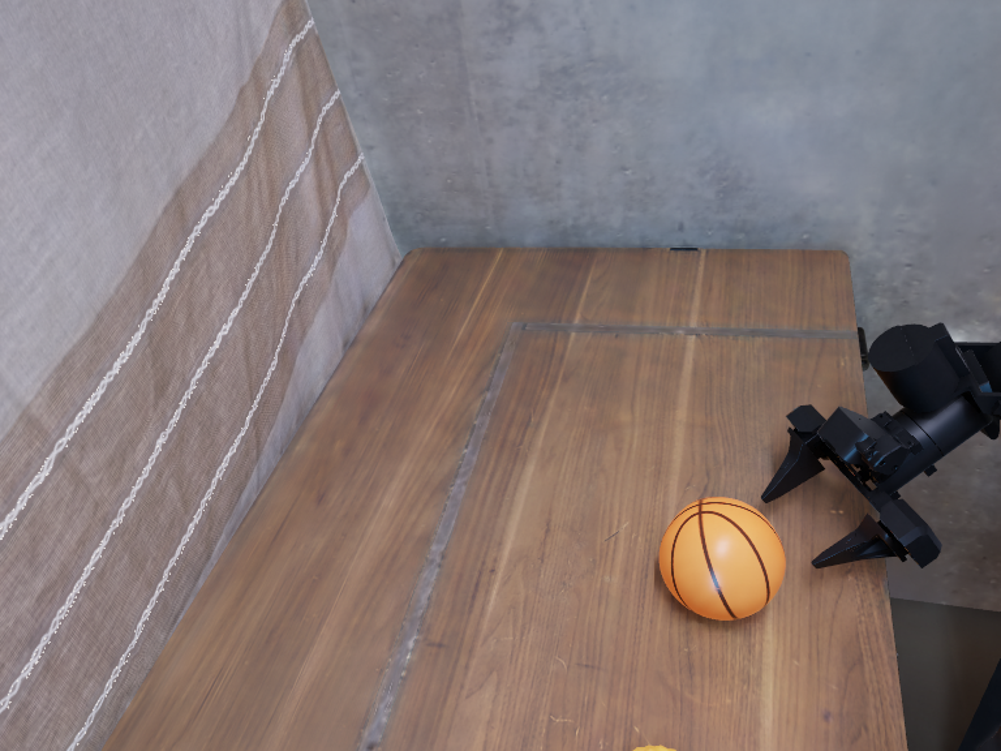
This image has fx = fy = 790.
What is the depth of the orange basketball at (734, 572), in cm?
70.9
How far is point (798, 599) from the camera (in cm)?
79.7
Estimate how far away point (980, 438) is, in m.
1.399
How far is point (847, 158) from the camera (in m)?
1.153
